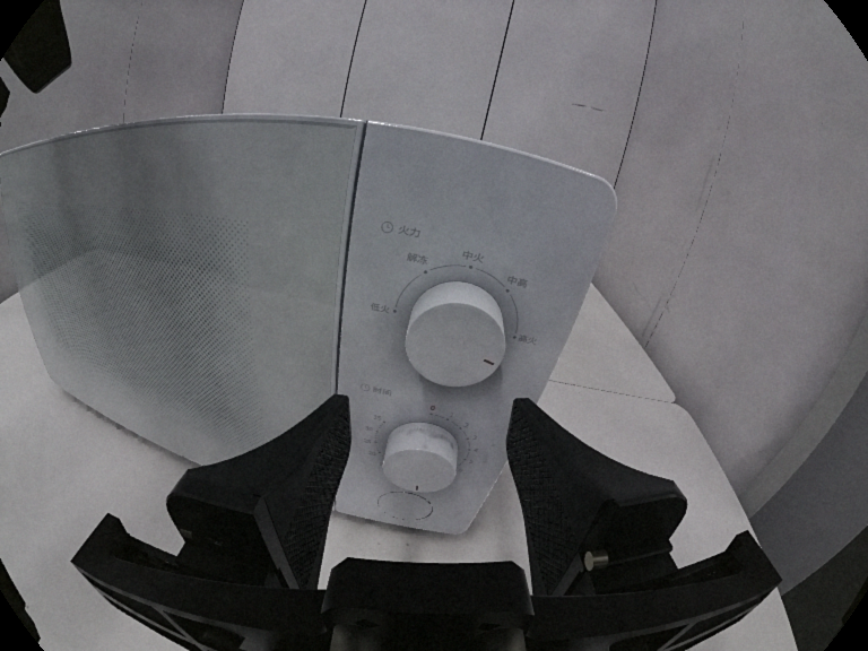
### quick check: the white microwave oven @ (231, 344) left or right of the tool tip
left

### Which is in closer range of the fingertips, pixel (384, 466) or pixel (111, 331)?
pixel (384, 466)

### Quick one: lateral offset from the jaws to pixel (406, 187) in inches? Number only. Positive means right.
-0.3

